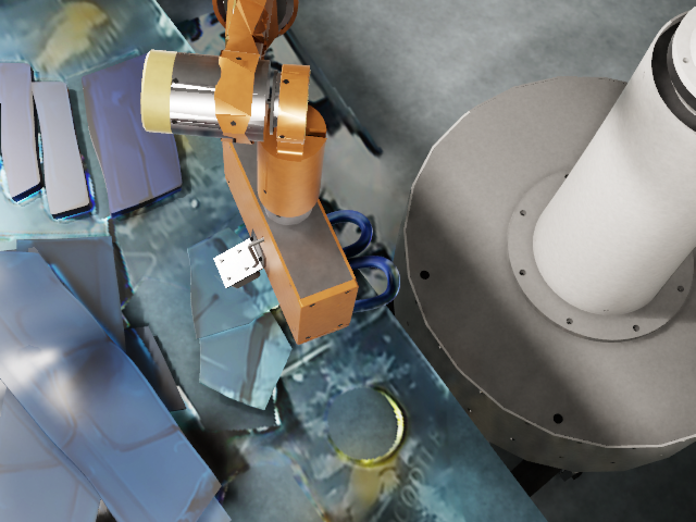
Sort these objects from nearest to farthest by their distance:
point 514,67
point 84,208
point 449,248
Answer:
point 84,208 → point 449,248 → point 514,67

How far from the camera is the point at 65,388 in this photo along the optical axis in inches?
29.13

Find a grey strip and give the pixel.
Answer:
(61, 195)

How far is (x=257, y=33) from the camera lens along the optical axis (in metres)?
0.642

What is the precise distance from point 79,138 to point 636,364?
75.8 centimetres

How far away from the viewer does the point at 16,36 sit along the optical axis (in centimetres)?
96.3

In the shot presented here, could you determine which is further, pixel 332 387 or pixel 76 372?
pixel 332 387

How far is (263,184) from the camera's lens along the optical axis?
67.8cm

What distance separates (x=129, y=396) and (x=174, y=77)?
0.279m

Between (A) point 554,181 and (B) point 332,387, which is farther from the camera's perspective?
(A) point 554,181

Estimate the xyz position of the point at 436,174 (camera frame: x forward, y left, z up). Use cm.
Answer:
(138.9, -12.1, 11.8)

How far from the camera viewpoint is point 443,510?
2.674 feet

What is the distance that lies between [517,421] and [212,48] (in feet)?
3.062

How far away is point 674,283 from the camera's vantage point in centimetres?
134.0

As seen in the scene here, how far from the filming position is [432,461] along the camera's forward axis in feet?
2.724

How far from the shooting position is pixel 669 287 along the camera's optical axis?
1.337m

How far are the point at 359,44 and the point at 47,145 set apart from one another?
1.049 metres

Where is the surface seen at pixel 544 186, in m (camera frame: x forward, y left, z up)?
(1.383, -0.266, 0.101)

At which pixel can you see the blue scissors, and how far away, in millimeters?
[386, 262], 886 millimeters
